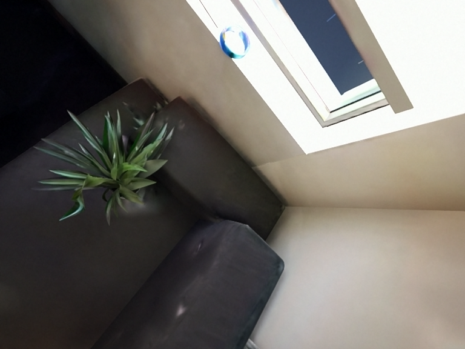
Q: Looking at the picture, what's the actual width of the blue tape roll @ (246,37) in mm? Just the number.
A: 93
Q: Need depth of the blue tape roll @ (246,37) from the camera. (in mm) Just the number.
A: 639
Q: What depth does the camera see the potted plant @ (130,175) at in mm? Just the number.
A: 666
